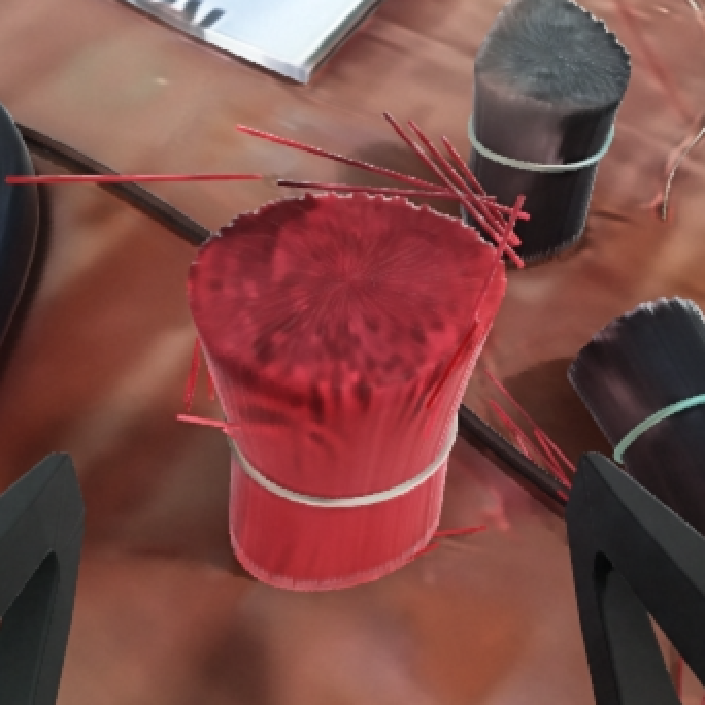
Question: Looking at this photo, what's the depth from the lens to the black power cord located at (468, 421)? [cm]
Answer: 23.4

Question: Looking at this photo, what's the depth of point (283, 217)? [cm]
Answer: 15.9

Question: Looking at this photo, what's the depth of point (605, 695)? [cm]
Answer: 11.8

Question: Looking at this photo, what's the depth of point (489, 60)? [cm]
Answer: 23.6

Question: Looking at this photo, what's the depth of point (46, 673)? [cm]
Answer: 11.5

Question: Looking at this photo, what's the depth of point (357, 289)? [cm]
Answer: 14.9

